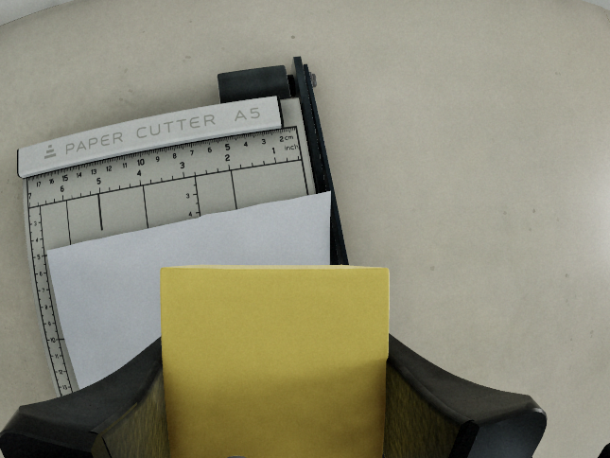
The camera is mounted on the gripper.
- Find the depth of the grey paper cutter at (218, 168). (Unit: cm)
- Around 19.3cm.
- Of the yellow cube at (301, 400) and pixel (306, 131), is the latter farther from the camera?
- Yes.
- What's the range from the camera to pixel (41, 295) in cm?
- Estimated at 17.6cm.
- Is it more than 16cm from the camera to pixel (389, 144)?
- Yes.
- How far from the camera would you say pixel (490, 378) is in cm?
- I'd say 24.3cm.
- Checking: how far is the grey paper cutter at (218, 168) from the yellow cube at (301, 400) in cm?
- About 13.6cm, straight-line.
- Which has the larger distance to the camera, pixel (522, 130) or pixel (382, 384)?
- The more distant is pixel (522, 130).
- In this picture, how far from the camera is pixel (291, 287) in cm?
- The depth is 9.3cm.
